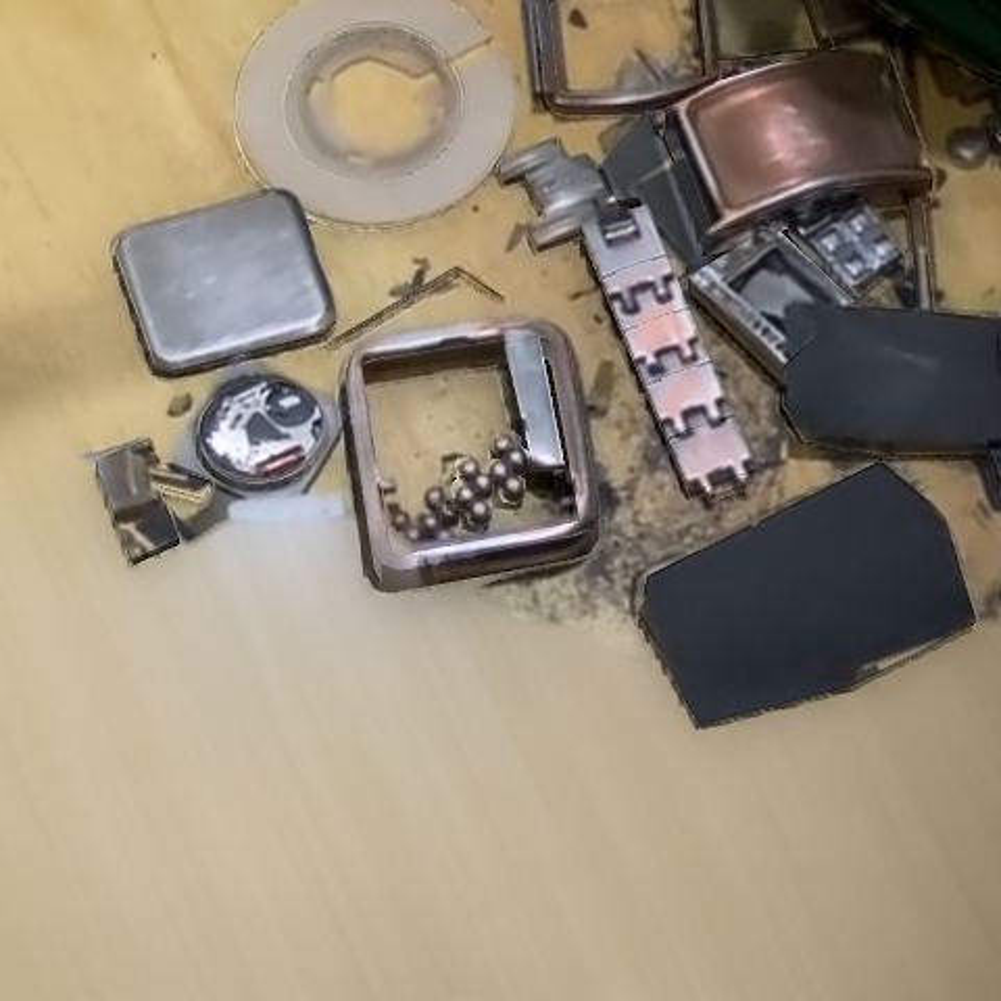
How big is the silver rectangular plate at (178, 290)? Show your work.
True size ≈ 3.4 cm
Endpoints: (135, 312), (318, 257)
Apparent size = sqrt((318 - 135)^2 + (312 - 257)^2) = 191 px
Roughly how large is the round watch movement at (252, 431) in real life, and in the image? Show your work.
True size ≈ 2.2 cm
Endpoints: (200, 431), (324, 431)
Apparent size = 324 - 200 = 124 px
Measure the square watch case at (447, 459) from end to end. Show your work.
True size ≈ 3.9 cm
Endpoints: (358, 474), (585, 436)
Apparent size = sqrt((585 - 358)^2 + (474 - 436)^2) = 230 px
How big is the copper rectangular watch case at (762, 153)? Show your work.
True size ≈ 4.2 cm
Endpoints: (680, 173), (911, 118)
Apparent size = sqrt((911 - 680)^2 + (173 - 118)^2) = 237 px
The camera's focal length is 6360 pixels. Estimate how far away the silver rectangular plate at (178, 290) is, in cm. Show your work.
Depth = focal length * true size / apparent size = 6360 * 3.4 / 191 = 113.2 cm
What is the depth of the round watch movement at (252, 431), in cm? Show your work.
Depth = focal length * true size / apparent size = 6360 * 2.2 / 124 = 112.8 cm
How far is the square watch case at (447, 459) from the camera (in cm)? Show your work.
Depth = focal length * true size / apparent size = 6360 * 3.9 / 230 = 107.8 cm
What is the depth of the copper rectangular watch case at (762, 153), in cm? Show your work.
Depth = focal length * true size / apparent size = 6360 * 4.2 / 237 = 112.7 cm
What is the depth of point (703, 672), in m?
1.074
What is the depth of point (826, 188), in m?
1.110
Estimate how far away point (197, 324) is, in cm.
111.1
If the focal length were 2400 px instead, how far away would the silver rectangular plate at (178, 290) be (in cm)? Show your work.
Depth = focal length * true size / apparent size = 2400 * 3.4 / 191 = 42.7 cm
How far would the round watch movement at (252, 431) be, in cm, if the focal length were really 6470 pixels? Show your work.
Depth = focal length * true size / apparent size = 6470 * 2.2 / 124 = 114.8 cm
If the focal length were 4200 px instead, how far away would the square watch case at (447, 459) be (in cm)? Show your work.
Depth = focal length * true size / apparent size = 4200 * 3.9 / 230 = 71.2 cm
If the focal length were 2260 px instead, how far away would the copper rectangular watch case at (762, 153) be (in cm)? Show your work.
Depth = focal length * true size / apparent size = 2260 * 4.2 / 237 = 40.1 cm
